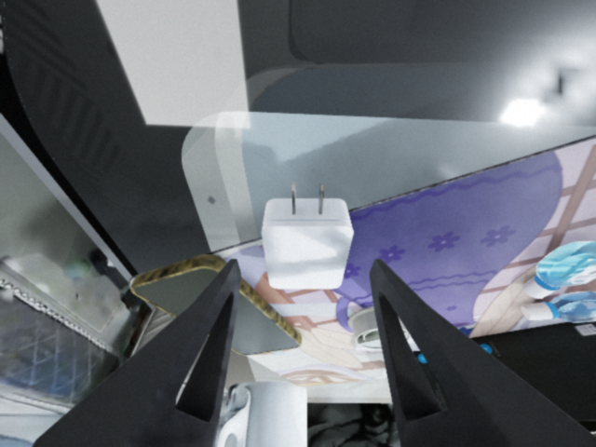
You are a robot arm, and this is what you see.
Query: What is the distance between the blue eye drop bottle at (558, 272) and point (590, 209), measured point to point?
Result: about 42 mm
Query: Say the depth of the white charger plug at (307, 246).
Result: about 111 mm
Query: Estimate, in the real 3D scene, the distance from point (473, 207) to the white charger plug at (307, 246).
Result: about 97 mm
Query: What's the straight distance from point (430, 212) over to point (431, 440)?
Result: about 100 mm
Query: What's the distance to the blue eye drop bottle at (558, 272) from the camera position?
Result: about 140 mm
